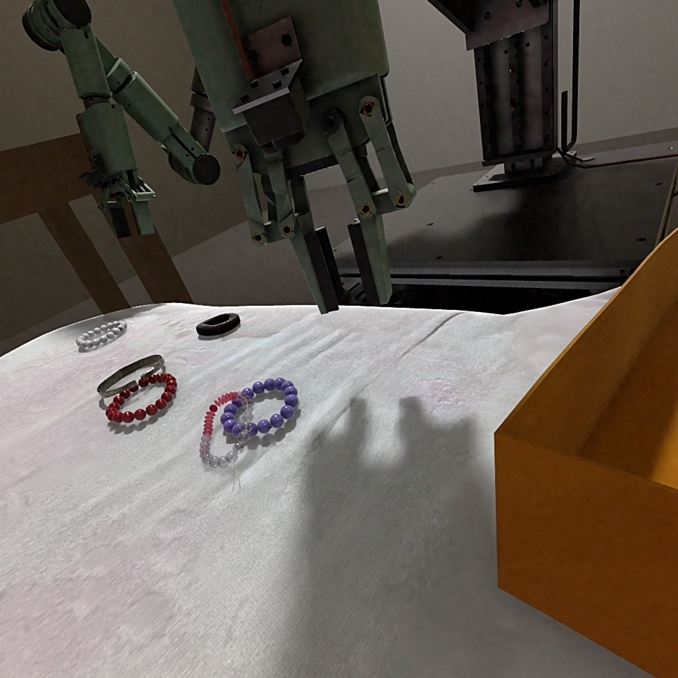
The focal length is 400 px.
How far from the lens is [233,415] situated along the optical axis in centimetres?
28.0

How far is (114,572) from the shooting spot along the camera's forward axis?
20.2 cm

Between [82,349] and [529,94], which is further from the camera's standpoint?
[529,94]

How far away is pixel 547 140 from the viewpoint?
79.3cm

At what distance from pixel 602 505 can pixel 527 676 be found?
0.214ft

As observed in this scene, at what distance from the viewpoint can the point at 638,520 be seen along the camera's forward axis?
0.088 metres

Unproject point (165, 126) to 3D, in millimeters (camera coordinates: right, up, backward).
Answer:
(-321, 394, -740)

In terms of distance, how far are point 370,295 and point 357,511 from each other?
4.80 inches

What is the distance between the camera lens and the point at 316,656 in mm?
151

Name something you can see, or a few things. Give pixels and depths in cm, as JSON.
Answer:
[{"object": "light grey bead bracelet", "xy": [115, 324], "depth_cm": 56.3}, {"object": "thick dark ring", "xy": [213, 329], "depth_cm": 42.1}, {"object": "red bead bracelet", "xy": [170, 380], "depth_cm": 34.5}, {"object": "metal cuff bangle", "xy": [148, 361], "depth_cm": 40.3}, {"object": "purple bead bracelet", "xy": [265, 424], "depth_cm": 25.9}]

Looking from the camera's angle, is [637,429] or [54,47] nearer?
[637,429]

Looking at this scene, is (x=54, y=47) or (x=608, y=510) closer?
(x=608, y=510)

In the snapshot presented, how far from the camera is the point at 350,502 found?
205 millimetres

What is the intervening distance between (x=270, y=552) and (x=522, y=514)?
0.131m

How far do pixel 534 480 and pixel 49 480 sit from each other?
1.045 feet

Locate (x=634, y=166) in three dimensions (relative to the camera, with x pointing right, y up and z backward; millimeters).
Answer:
(547, 321, -742)

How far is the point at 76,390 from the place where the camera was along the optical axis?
42.1 cm

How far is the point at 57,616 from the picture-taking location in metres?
0.185
